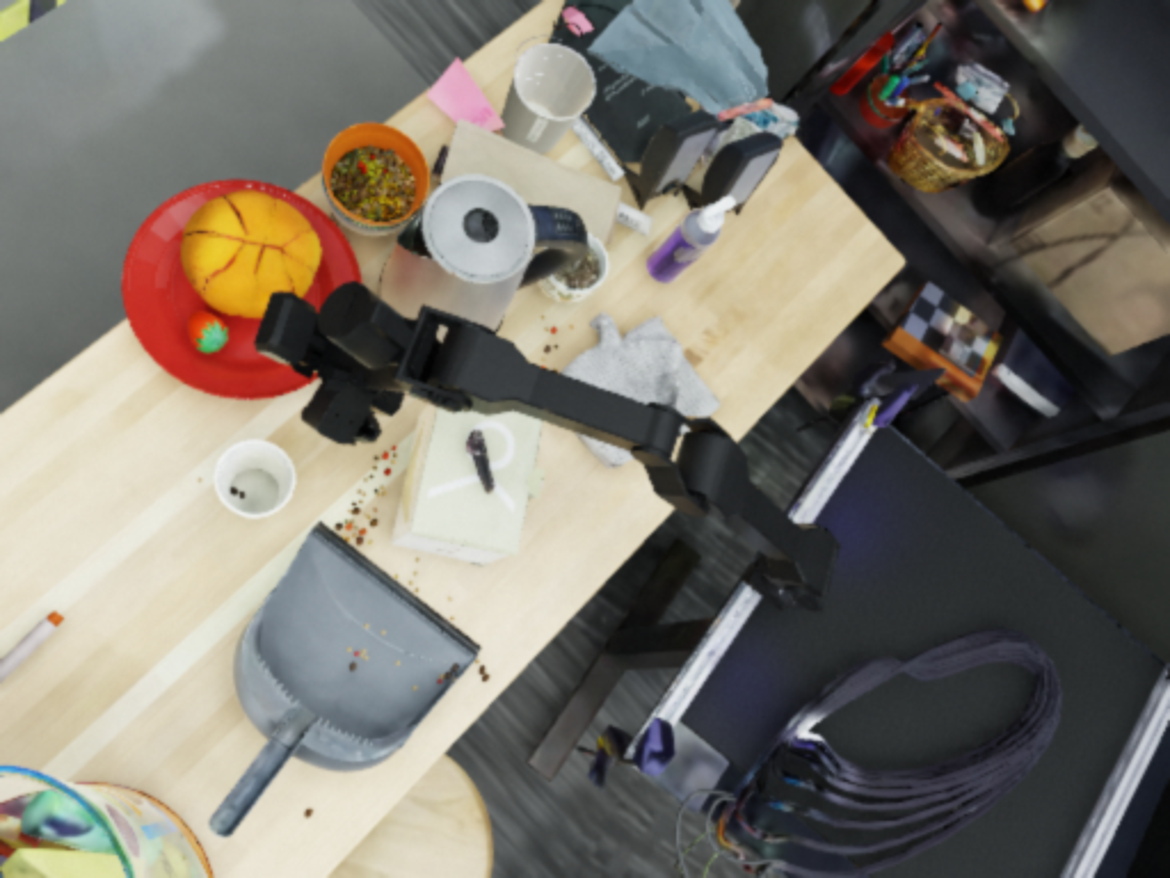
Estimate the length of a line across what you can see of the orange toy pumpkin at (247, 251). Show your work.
True span ≈ 14.1 cm
Opposite edges: (189, 281), (307, 222)
Apparent span = √((307 - 189)² + (281 - 222)²) = 132 px
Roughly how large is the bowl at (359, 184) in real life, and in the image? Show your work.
True span ≈ 12.0 cm
Opposite edges: (324, 174), (429, 174)
Apparent span = 429 - 324 = 105 px
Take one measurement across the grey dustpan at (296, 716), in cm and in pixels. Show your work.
True span ≈ 31.8 cm
Opposite edges: (210, 828), (401, 583)
Apparent span = √((401 - 210)² + (828 - 583)²) = 311 px
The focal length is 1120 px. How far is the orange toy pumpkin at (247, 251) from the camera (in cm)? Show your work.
Depth = focal length · true span / apparent span = 1120 · 14.1 / 132 = 119.6 cm
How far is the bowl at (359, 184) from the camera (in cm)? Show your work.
Depth = focal length · true span / apparent span = 1120 · 12.0 / 105 = 128.0 cm
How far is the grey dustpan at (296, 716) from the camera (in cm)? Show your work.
Depth = focal length · true span / apparent span = 1120 · 31.8 / 311 = 114.5 cm
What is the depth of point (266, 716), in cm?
113.1
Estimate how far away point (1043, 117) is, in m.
1.947
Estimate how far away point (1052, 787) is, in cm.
149.6
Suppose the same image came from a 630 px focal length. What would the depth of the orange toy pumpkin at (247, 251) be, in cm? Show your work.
Depth = focal length · true span / apparent span = 630 · 14.1 / 132 = 67.3 cm
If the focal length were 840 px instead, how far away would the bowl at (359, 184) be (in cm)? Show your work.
Depth = focal length · true span / apparent span = 840 · 12.0 / 105 = 96.0 cm
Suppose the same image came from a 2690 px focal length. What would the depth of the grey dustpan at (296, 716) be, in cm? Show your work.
Depth = focal length · true span / apparent span = 2690 · 31.8 / 311 = 275.1 cm
